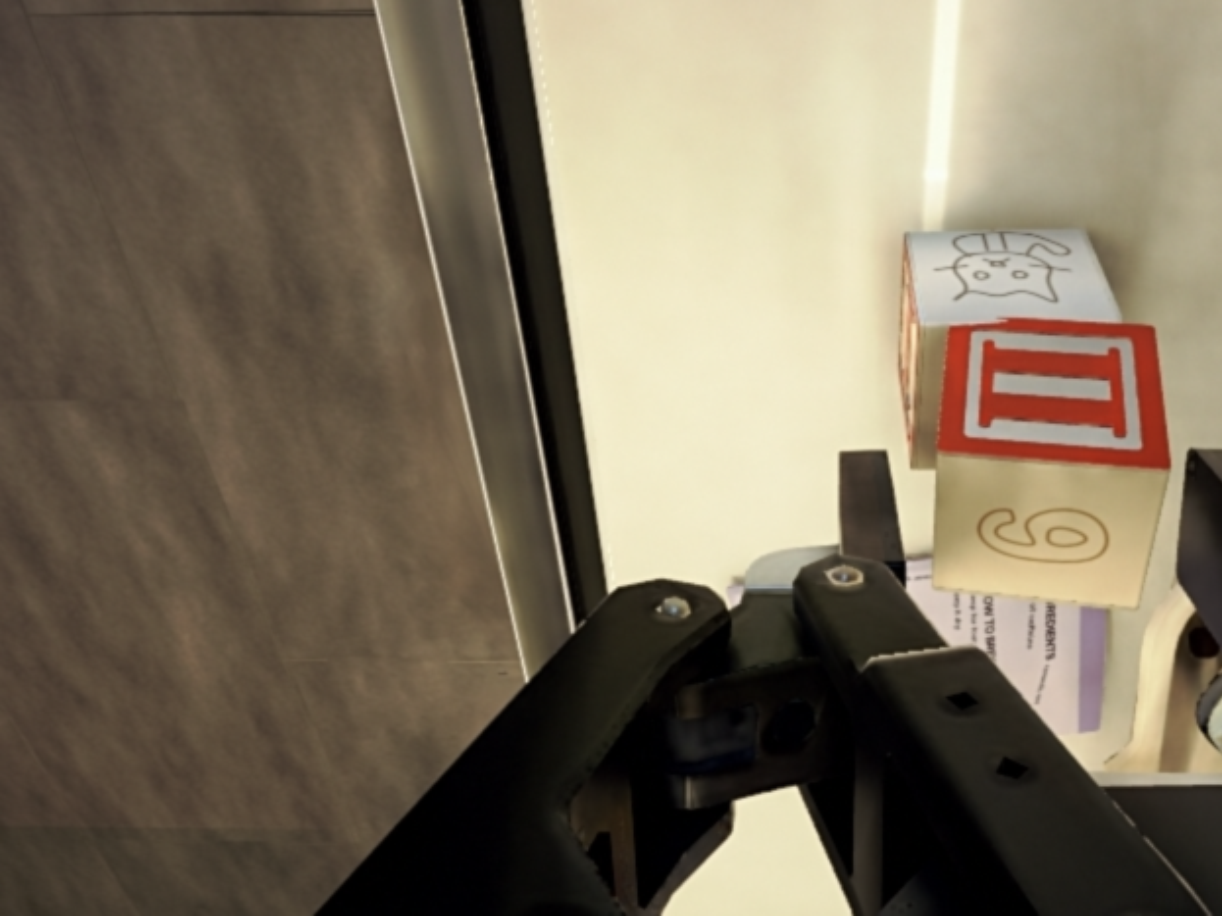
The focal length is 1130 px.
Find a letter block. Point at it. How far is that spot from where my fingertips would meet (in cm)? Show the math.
Where the fingertips would meet: pixel (1026, 508), depth ≈ 17.0 cm
Letter block: pixel (1058, 430), depth ≈ 15.0 cm
Ahead = object depth − fingertip depth = 15.0 − 17.0 = -2.0 cm
Right of the fingertips ≈ -0.1 cm
Down from the fingertips ≈ -1.3 cm
Distance = √(ahead² + right² + down²) = √((-2.0)² + (-0.1)² + (-1.3)²) = 2.4 cm
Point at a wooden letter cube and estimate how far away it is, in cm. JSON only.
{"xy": [1020, 289], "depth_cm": 17.4}
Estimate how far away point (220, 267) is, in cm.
122.4
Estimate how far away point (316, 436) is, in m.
1.358
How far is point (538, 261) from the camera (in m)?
0.263
